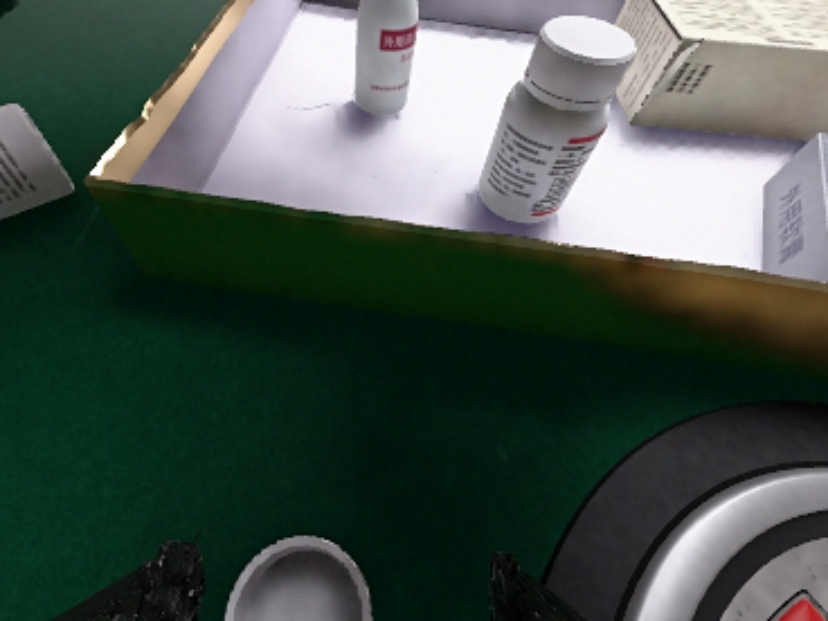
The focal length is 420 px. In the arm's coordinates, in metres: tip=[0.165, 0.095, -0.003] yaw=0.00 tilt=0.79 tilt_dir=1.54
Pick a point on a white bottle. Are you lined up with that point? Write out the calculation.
White bottle: pixel (383, 21)
Spot straight below the gripper: (344, 578)
Error right in the image ~ 0.003 m
Error up in the image ~ 0.197 m
Image right, in the arm's axes = (cos(yaw), sin(yaw)) = (cos(0.00), sin(0.00)) = (1.000, 0.000)
Image up, in the arm's axes = (-sin(yaw), cos(yaw)) = (0.000, 1.000)
Move = error right * image right + error up * image up = 0.003 * (1.000, 0.000) + 0.197 * (0.000, 1.000) = (0.003, 0.197) m
Goal = tip + move = (0.165, 0.095) + (0.003, 0.197) = (0.168, 0.292) m
Length of the move = sqrt(0.003**2 + 0.197**2) = 0.197 m
Lined up (within 0.02 m)? 0.197 >= 0.02, so no
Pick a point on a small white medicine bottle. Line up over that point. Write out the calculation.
Small white medicine bottle: pixel (534, 142)
Spot straight below the gripper: (344, 578)
Error right in the image ~ 0.056 m
Error up in the image ~ 0.128 m
Image right, in the arm's axes = (cos(yaw), sin(yaw)) = (cos(0.00), sin(0.00)) = (1.000, 0.000)
Image up, in the arm's axes = (-sin(yaw), cos(yaw)) = (0.000, 1.000)
Move = error right * image right + error up * image up = 0.056 * (1.000, 0.000) + 0.128 * (0.000, 1.000) = (0.056, 0.128) m
Goal = tip + move = (0.165, 0.095) + (0.056, 0.128) = (0.221, 0.223) m
Length of the move = sqrt(0.056**2 + 0.128**2) = 0.140 m
Already lined up (within 0.02 m)? 0.140 >= 0.02, so no
